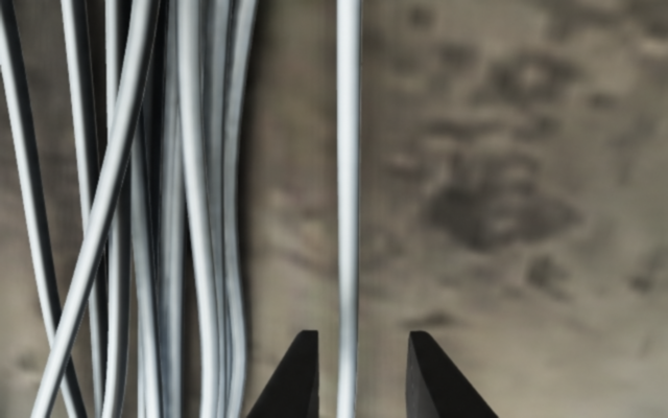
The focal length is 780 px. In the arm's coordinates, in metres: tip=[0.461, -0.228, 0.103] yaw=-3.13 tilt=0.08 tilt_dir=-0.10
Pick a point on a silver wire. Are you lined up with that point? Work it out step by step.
Silver wire: pixel (38, 240)
Spot straight below the gripper: (366, 303)
Offset right in the image ≈ -0.055 m
Offset up in the image ≈ 0.017 m
Image right, in the arm's axes = (cos(yaw), sin(yaw)) = (cos(-3.13), sin(-3.13)) = (-1.000, -0.012)
Image up, in the arm's axes = (-sin(yaw), cos(yaw)) = (0.012, -1.000)
Move = offset right × image right + offset up × image up = -0.055 × (-1.000, -0.012) + 0.017 × (0.012, -1.000) = (0.055, -0.016) m
Target = tip + move = (0.461, -0.228) + (0.055, -0.016) = (0.516, -0.244) m
Distance to move = √(0.055² + (-0.016)²) = 0.057 m
Lined up (within 0.02 m)? 0.057 ≥ 0.02, so no
